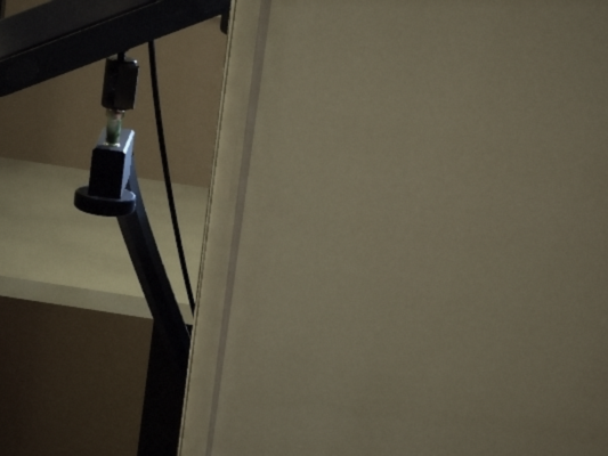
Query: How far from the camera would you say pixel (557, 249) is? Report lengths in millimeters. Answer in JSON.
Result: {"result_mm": 755}
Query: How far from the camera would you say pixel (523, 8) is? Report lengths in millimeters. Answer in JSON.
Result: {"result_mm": 739}
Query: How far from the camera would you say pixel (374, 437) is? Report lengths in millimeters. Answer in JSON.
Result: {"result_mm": 768}
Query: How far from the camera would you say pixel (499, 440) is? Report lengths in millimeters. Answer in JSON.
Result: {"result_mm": 769}
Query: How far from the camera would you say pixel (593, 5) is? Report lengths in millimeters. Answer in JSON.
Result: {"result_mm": 739}
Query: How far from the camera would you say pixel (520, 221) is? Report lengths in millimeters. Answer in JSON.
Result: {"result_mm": 753}
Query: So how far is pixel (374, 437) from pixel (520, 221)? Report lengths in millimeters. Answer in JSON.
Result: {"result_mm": 82}
